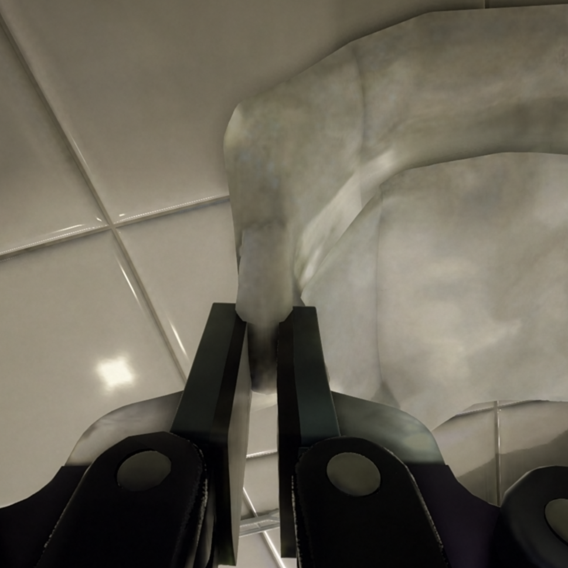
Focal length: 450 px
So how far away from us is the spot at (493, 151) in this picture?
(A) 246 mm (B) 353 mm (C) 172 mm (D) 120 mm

(D) 120 mm

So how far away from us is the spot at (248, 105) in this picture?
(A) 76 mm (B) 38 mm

(A) 76 mm

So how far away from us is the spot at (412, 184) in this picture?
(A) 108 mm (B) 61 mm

(A) 108 mm

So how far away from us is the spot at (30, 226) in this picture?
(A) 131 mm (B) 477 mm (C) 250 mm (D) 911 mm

(A) 131 mm

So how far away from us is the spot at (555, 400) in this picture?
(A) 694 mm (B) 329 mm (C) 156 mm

(C) 156 mm

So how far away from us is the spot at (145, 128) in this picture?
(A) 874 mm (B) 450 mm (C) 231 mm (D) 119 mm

(D) 119 mm

